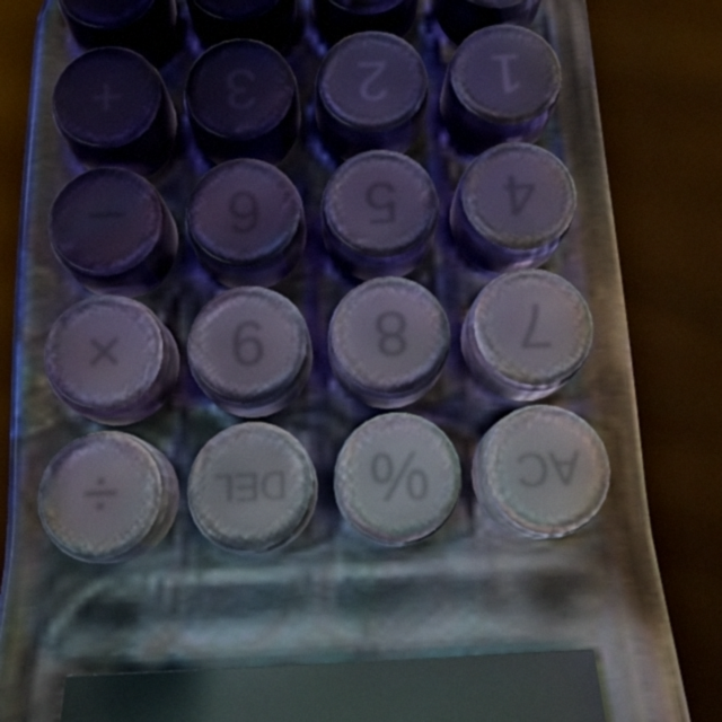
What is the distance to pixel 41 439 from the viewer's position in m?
0.108

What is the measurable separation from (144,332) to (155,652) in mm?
46

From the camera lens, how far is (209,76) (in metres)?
0.106

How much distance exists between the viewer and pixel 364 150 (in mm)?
107

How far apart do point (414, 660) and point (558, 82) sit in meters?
0.087

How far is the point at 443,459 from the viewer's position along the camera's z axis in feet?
0.306

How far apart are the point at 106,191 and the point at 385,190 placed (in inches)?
1.63

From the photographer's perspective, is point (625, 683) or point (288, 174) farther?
point (288, 174)

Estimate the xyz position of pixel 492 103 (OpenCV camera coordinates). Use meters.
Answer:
(0.020, -0.039, 0.104)

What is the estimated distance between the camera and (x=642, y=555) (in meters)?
0.100

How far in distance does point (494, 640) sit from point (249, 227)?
69 millimetres

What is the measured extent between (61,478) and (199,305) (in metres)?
0.034

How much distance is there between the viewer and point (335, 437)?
10.7 cm

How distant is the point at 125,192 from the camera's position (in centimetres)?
10.2

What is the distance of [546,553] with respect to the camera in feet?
0.334

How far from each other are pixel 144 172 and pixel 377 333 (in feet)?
0.156

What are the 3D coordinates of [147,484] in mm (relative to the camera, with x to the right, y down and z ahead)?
(-29, 17, 94)

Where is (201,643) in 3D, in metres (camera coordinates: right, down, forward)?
(-0.023, 0.040, 0.099)

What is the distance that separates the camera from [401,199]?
10.1 cm
